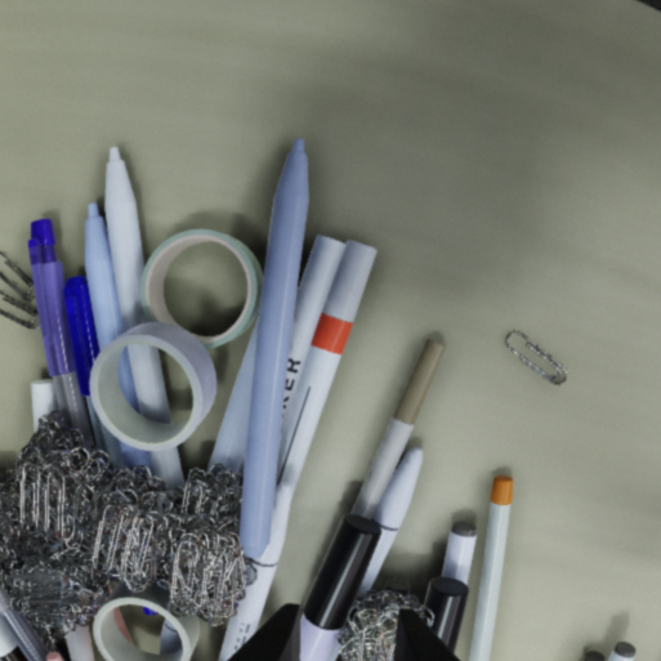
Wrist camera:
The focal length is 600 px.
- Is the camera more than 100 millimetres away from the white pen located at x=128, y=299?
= yep
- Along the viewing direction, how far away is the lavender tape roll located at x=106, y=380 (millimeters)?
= 207
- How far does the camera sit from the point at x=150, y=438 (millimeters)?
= 206
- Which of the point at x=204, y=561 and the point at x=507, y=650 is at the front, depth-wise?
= point at x=204, y=561
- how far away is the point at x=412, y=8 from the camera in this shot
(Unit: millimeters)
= 214
